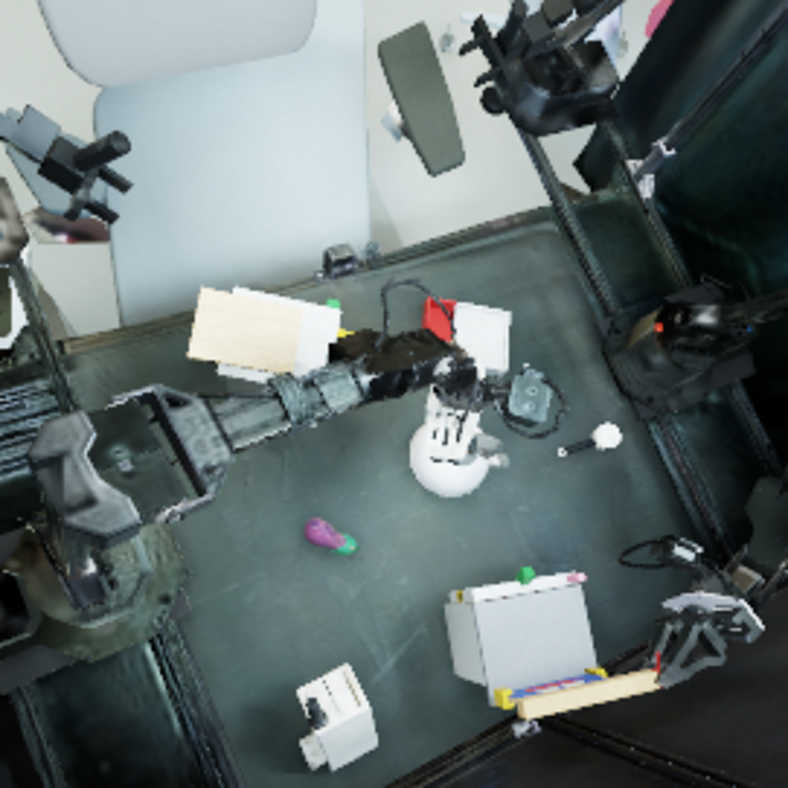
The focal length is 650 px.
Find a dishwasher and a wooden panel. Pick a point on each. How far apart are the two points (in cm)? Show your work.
Dishwasher: at (527, 626), depth ≈ 83.2 cm
Wooden panel: at (213, 341), depth ≈ 78.0 cm
Difference across the image ≈ 52.4 cm
Depth difference = 83.2 - 78.0 = 5.2 cm
Total distance = √(difference across the image² + depth difference²) = √(52.4² + 5.2²) = 52.7 cm
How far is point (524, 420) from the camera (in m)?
0.72
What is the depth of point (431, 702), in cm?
93.7
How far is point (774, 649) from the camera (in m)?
0.85
